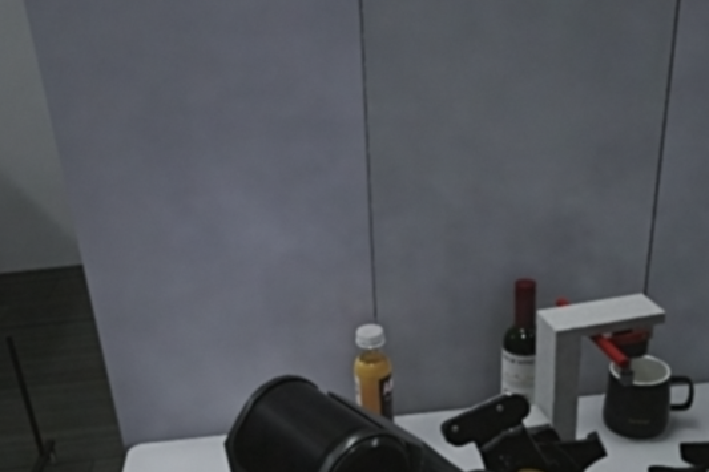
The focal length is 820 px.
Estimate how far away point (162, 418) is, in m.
1.272
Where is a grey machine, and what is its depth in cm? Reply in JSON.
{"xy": [636, 329], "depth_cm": 88.6}
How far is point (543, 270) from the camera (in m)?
1.203
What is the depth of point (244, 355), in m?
1.232
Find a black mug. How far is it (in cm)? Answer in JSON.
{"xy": [633, 416], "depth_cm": 117.1}
